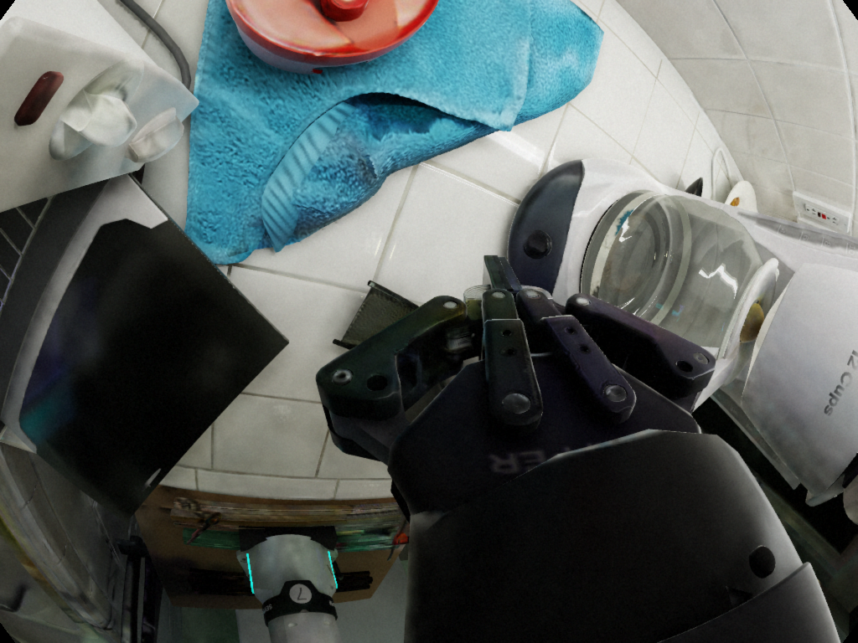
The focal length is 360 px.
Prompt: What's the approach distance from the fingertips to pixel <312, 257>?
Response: 8.2 cm.

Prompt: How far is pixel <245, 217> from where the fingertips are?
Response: 16.7 cm.

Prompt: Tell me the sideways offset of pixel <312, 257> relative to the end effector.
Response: 11.6 cm to the left.

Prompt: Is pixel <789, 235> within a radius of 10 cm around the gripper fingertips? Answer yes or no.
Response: No.

